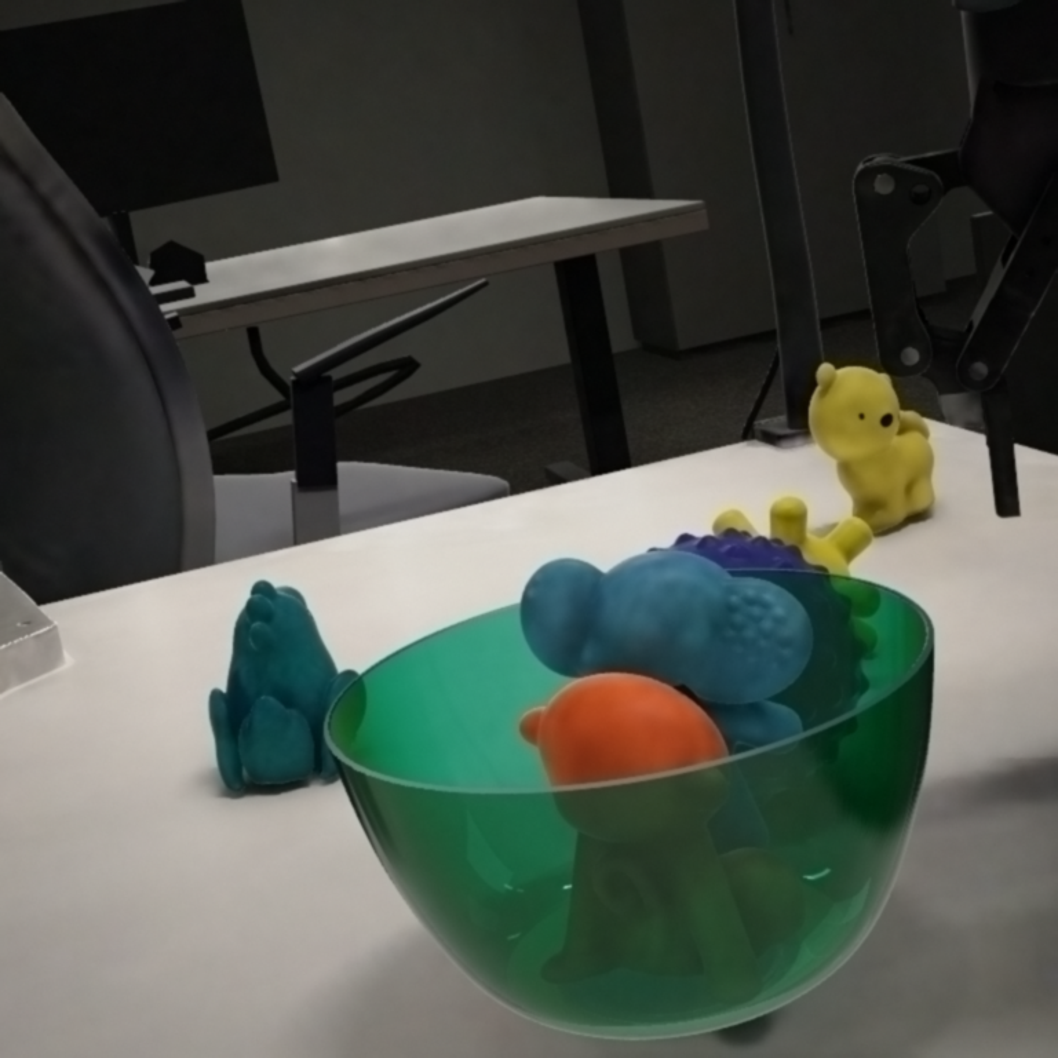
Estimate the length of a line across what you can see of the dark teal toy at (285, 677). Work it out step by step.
True size: about 7.0 cm
Opposite edges: (262, 783), (303, 598)
Apparent size = sqrt((303 - 262)^2 + (783 - 598)^2) = 189 px
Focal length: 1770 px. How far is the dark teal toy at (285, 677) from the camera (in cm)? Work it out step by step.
Depth = focal length * true size / apparent size = 1770 * 7.0 / 189 = 65.6 cm
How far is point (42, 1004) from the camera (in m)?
0.503
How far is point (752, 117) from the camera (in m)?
0.993
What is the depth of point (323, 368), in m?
1.793
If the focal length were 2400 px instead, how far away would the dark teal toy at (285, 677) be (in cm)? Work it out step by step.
Depth = focal length * true size / apparent size = 2400 * 7.0 / 189 = 88.9 cm
